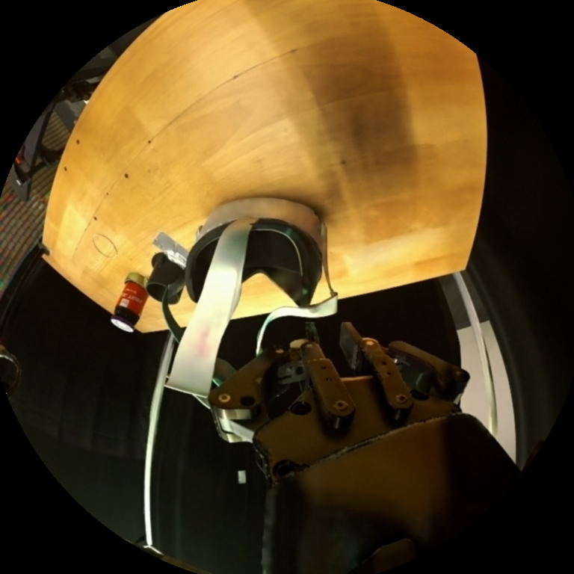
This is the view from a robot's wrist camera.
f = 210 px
Question: Can you tell me whether the white vr headset @ (297, 239) or the container @ (135, 306) is closer to the camera?
Answer: I'd say the white vr headset.

Question: What's the camera depth reading for pixel (99, 184)?
Answer: Roughly 224 mm.

Question: How far does pixel (182, 140) lie from the point of view of this shot?
Answer: That's 195 mm.

